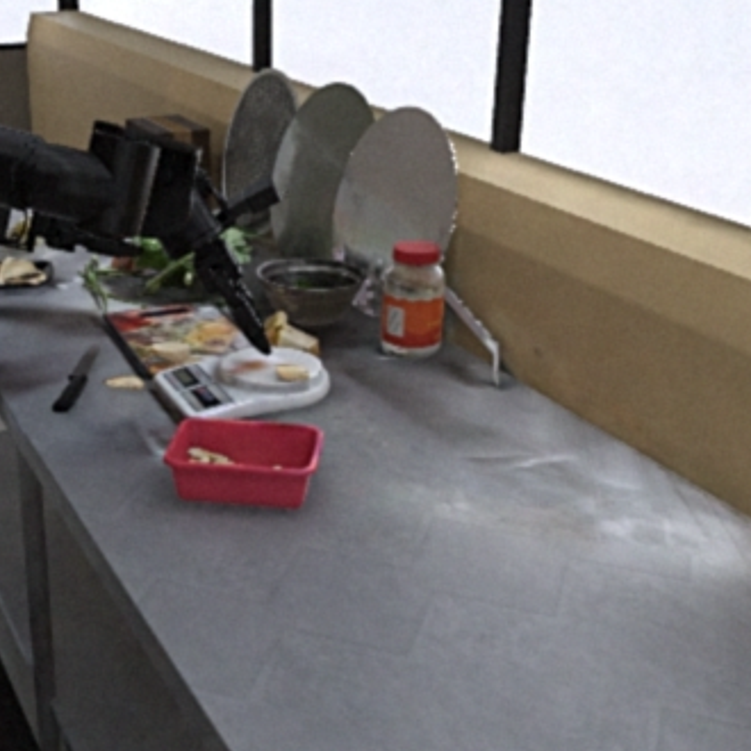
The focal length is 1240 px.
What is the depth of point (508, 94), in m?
2.062
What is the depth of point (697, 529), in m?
1.458
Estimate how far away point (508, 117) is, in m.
2.078
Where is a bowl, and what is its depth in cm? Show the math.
Pixel: (287, 271)
Edge pixels: (266, 291), (356, 291)
Size in pixels = 356 − 266 = 90 px
Real size ≈ 15.1 cm
Distance = focal length × real size / size in pixels = 1240 × 15.1 / 90 = 208.0 cm
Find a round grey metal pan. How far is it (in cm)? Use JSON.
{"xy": [310, 155], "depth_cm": 240.1}
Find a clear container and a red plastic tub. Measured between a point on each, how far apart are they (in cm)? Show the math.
Clear container: at (413, 294), depth ≈ 191.9 cm
Red plastic tub: at (303, 451), depth ≈ 159.5 cm
Difference across the image ≈ 29.3 cm
Depth difference = 191.9 − 159.5 = 32.4 cm
Straight-line distance = √(difference across the image² + depth difference²) = √(29.3² + 32.4²) = 43.7 cm
